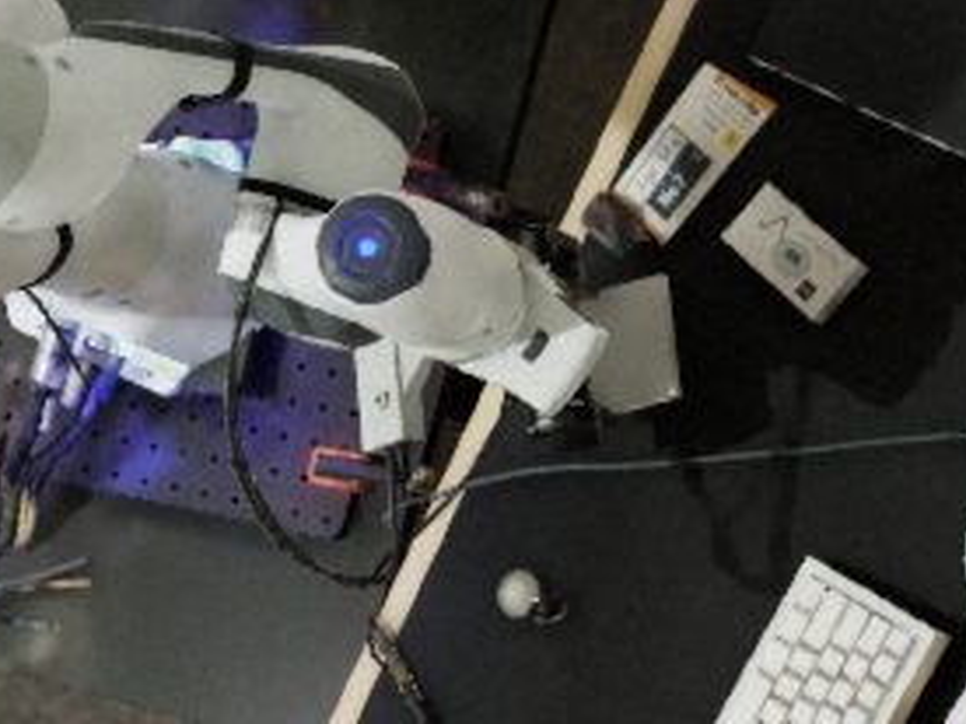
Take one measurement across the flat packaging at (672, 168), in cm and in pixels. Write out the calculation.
Actual size ≈ 14.7 cm
Edges: (606, 247), (743, 84)
Size in pixels = √((743 - 606)² + (247 - 84)²) = 213 px
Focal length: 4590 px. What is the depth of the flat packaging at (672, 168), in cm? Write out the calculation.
Depth = focal length · actual size / size in pixels = 4590 · 14.7 / 213 = 316.8 cm
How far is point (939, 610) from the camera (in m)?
3.00
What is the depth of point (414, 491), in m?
3.21
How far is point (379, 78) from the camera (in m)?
2.86
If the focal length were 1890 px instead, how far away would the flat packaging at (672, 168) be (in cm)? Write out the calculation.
Depth = focal length · actual size / size in pixels = 1890 · 14.7 / 213 = 130.4 cm
